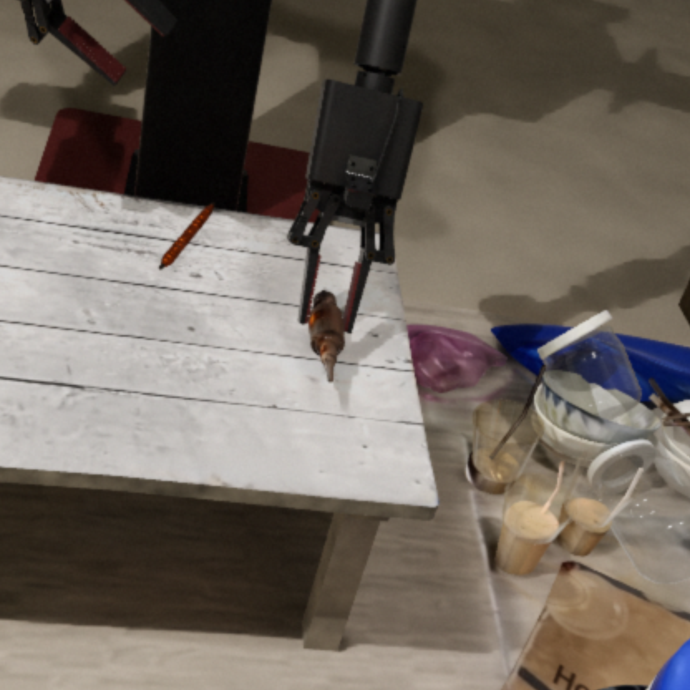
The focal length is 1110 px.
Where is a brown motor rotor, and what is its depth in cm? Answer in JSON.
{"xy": [329, 334], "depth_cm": 107.4}
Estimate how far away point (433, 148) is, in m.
2.226
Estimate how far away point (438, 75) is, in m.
2.507
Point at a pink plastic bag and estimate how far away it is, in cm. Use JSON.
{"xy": [440, 355], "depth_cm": 160.0}
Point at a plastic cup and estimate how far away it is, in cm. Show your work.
Pixel: (524, 503)
Endpoints: (530, 571), (544, 474)
Span in the image = sqrt((544 - 530)^2 + (571 - 474)^2) = 98 px
True span: about 12.2 cm
Depth = focal length * true span / span in the image = 1110 * 12.2 / 98 = 138.2 cm
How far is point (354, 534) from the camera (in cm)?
110.2
